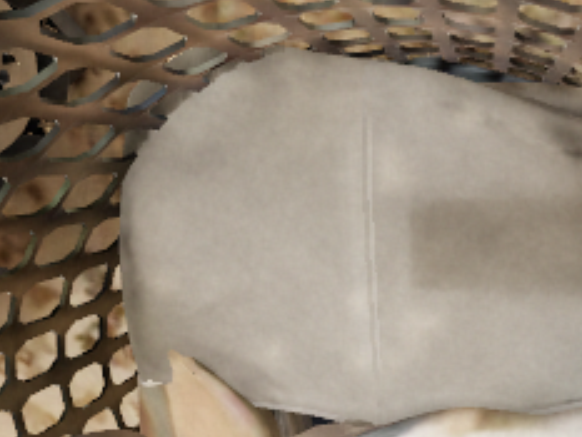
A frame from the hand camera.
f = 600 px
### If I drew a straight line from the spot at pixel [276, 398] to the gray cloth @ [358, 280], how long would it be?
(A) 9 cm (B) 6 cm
(A) 9 cm

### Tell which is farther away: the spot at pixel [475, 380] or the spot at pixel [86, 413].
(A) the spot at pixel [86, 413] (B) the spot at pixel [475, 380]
(A) the spot at pixel [86, 413]

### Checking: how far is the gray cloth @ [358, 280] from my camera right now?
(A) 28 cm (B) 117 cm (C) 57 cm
(A) 28 cm

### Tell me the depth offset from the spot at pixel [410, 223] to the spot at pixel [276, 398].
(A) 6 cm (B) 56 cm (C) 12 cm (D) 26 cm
(A) 6 cm

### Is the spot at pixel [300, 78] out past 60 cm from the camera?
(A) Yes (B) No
(B) No

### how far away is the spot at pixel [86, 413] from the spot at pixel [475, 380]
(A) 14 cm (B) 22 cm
(B) 22 cm

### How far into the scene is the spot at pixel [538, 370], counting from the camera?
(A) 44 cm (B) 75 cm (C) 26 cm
(C) 26 cm

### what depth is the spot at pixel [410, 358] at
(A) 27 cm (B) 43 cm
(A) 27 cm

